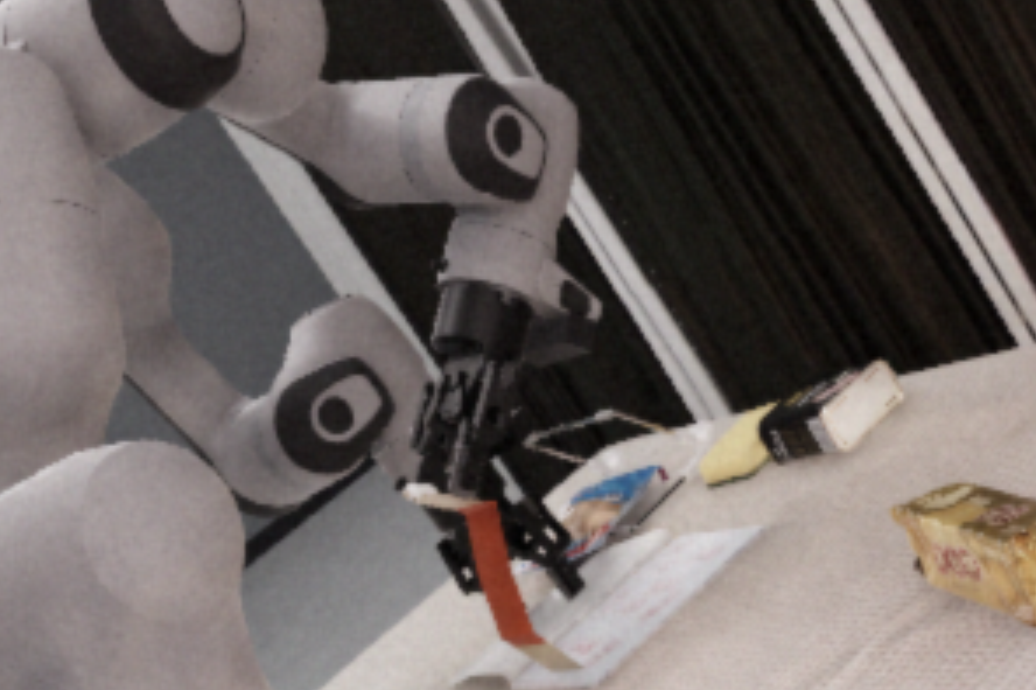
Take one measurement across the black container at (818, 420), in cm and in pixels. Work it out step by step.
True size ≈ 12.7 cm
Edge pixels: (772, 458), (888, 365)
Size in pixels = √((888 - 772)² + (458 - 365)²) = 149 px
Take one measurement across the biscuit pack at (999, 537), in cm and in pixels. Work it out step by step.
True size ≈ 7.4 cm
Edge pixels: (973, 601), (1018, 494)
Size in pixels = √((1018 - 973)² + (601 - 494)²) = 116 px
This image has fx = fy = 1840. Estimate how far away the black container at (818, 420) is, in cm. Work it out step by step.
Distance = focal length · true size / size in pixels = 1840 · 12.7 / 149 = 156.8 cm
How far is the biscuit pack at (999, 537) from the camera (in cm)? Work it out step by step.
Distance = focal length · true size / size in pixels = 1840 · 7.4 / 116 = 117.4 cm
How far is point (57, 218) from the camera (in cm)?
97.1
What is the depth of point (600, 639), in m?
1.500
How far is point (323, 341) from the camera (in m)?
1.575
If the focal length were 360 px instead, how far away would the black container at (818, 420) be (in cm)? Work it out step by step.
Distance = focal length · true size / size in pixels = 360 · 12.7 / 149 = 30.7 cm
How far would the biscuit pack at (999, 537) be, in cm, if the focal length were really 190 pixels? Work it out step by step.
Distance = focal length · true size / size in pixels = 190 · 7.4 / 116 = 12.1 cm
